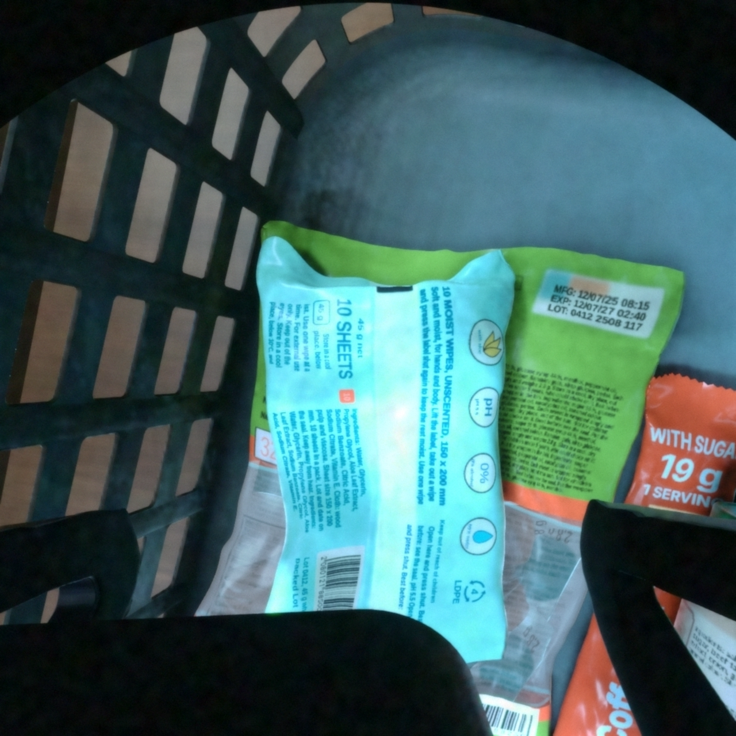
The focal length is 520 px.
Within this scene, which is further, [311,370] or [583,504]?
[583,504]

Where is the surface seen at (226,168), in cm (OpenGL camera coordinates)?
(-4.1, 5.8, -15.1)

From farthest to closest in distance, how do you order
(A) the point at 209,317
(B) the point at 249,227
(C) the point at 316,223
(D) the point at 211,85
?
(B) the point at 249,227, (C) the point at 316,223, (A) the point at 209,317, (D) the point at 211,85

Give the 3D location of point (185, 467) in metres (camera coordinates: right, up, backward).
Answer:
(-0.083, -0.045, -0.237)

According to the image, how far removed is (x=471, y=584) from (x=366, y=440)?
53 millimetres

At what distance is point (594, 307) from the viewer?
17.2 cm

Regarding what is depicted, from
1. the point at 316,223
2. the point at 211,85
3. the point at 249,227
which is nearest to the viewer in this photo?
the point at 211,85

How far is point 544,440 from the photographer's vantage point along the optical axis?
0.565ft

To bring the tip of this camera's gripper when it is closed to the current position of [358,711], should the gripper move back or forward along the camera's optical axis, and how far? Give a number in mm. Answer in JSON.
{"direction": "back", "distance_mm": 81}

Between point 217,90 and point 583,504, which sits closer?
point 217,90

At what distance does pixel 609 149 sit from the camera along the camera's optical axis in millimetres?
179

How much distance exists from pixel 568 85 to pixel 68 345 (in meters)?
0.174

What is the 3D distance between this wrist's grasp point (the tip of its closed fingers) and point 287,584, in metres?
0.062

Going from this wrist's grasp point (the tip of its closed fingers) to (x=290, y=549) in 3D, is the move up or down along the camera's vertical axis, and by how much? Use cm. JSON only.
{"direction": "down", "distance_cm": 2.0}

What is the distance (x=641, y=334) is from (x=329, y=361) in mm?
105

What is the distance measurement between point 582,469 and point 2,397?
0.162 metres

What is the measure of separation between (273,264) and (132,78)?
0.056 m

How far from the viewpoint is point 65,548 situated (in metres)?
0.077

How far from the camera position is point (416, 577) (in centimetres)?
15.3

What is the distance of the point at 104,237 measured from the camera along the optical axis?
0.382ft

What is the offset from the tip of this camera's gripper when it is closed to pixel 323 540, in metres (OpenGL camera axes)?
(-0.010, -0.017, -0.051)

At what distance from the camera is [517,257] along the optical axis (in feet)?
0.545

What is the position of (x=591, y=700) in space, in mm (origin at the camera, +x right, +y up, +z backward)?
(74, -110, -172)

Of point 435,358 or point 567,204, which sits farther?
point 567,204

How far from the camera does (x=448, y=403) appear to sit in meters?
0.149

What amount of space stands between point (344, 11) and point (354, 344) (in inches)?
4.03

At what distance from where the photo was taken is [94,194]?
24.3cm
